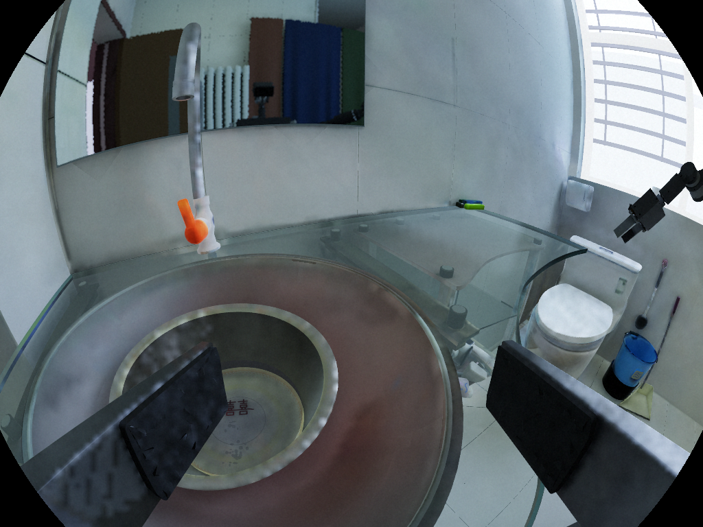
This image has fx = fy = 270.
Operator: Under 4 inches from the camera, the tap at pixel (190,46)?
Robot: no
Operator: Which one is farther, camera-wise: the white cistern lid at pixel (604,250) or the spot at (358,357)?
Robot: the white cistern lid at pixel (604,250)
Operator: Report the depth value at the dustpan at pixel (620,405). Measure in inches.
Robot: 29.1 inches
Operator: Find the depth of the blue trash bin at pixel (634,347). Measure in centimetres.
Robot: 82.5 centimetres
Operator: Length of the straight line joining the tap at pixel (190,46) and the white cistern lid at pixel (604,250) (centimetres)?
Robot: 159.4 centimetres
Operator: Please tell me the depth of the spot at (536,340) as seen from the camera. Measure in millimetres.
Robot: 818 millimetres
